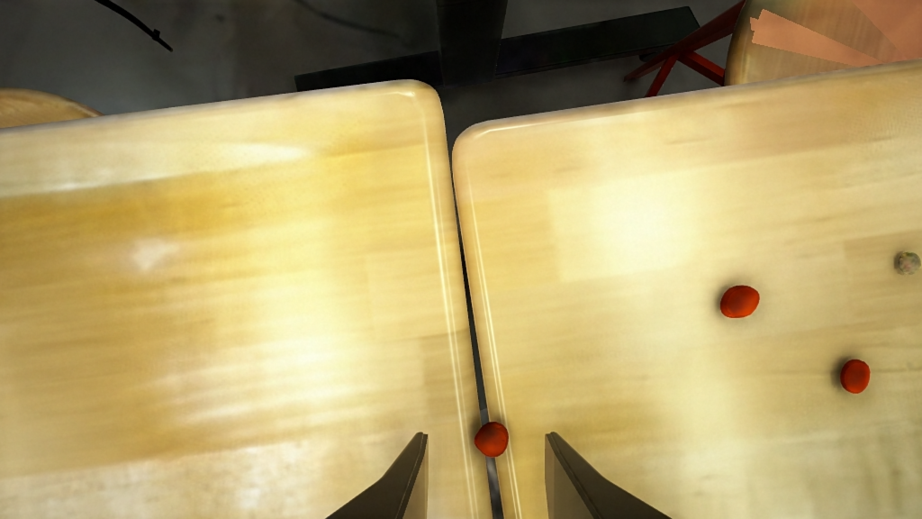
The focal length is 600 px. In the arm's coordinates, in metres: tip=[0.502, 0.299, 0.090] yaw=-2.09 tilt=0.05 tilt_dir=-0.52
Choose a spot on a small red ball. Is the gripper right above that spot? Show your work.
Small red ball: at (489, 446)
Going straight down, the gripper lands at: (482, 428)
Gap right in the picture ≈ 0.002 m
Gap up in the picture ≈ -0.005 m
Picture right, in the arm's axes = (cos(yaw), sin(yaw)) = (cos(-2.09), sin(-2.09)) = (-0.496, -0.868)
Picture up, in the arm's axes = (-sin(yaw), cos(yaw)) = (0.868, -0.496)
Move = gap right * picture right + gap up * picture up = 0.002 * (-0.496, -0.868) + (-0.005) * (0.868, -0.496) = (-0.005, 0.001) m
Target = tip + move = (0.502, 0.299) + (-0.005, 0.001) = (0.497, 0.300) m
Distance to move = sqrt((-0.005)^2 + 0.001^2) = 0.005 m
Lined up (within 0.02 m)? 0.005 < 0.02, so yes
